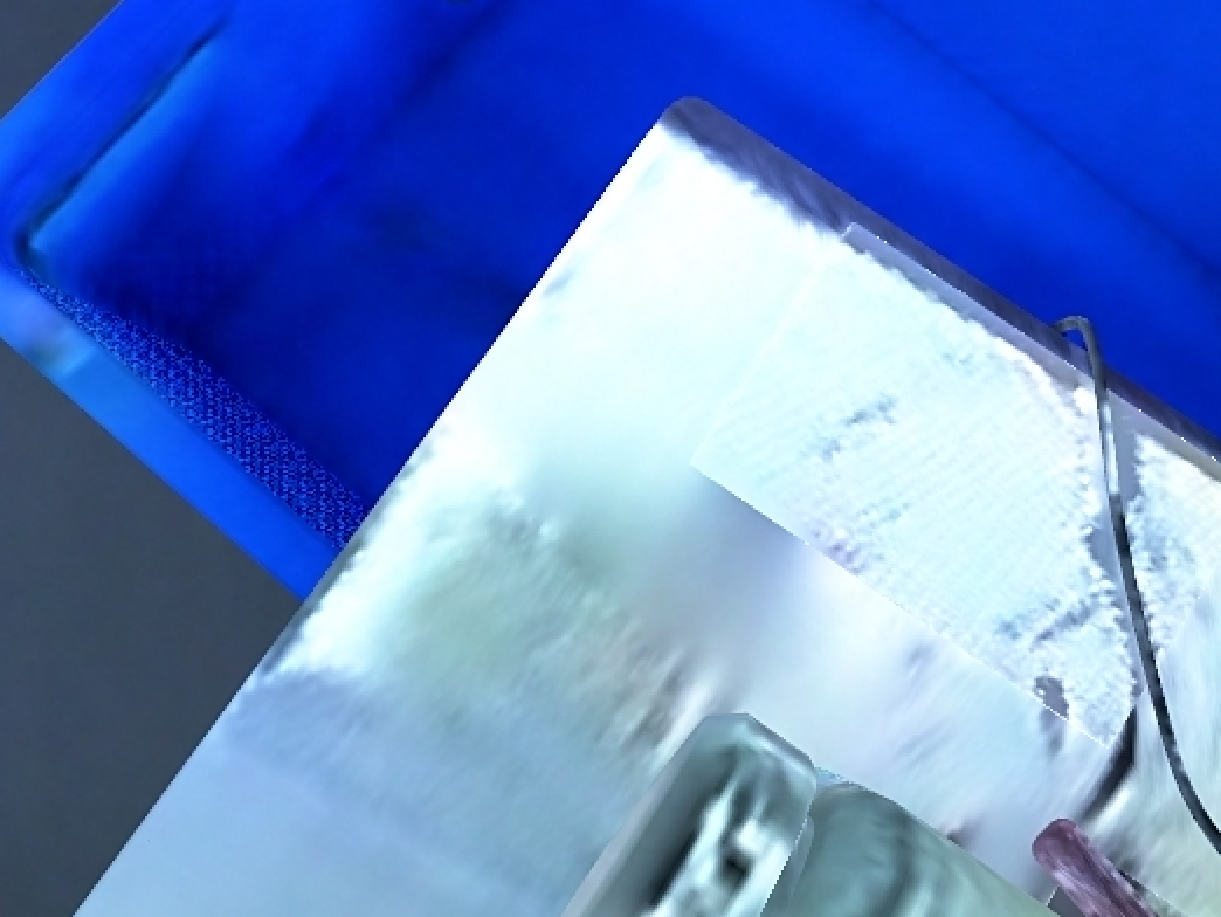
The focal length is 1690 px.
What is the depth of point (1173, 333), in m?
0.81
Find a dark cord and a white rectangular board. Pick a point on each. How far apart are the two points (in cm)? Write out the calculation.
Dark cord: pixel (1128, 571), depth ≈ 47.2 cm
White rectangular board: pixel (911, 396), depth ≈ 48.5 cm
Difference in the image plane ≈ 7.6 cm
Depth difference = 48.5 - 47.2 = 1.3 cm
Distance = √(difference in the image plane² + depth difference²) = √(7.6² + 1.3²) = 7.7 cm
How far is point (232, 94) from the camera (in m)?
0.68
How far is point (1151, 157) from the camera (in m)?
0.78
